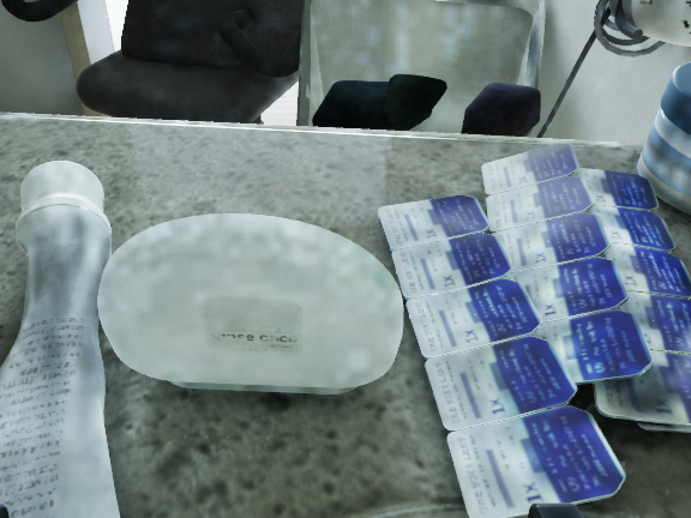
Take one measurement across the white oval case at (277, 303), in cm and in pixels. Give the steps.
Physical size ~ 7.4 cm
Edge pixels: (98, 295), (402, 309)
Apparent size = sqrt((402 - 98)**2 + (309 - 295)**2) = 304 px
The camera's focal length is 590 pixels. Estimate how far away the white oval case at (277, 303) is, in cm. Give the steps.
Depth = focal length * physical size / apparent size = 590 * 7.4 / 304 = 14.4 cm
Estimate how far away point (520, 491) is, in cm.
16.7
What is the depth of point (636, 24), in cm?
56.2
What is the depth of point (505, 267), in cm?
23.1
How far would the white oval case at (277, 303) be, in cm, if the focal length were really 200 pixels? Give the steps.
Depth = focal length * physical size / apparent size = 200 * 7.4 / 304 = 4.9 cm
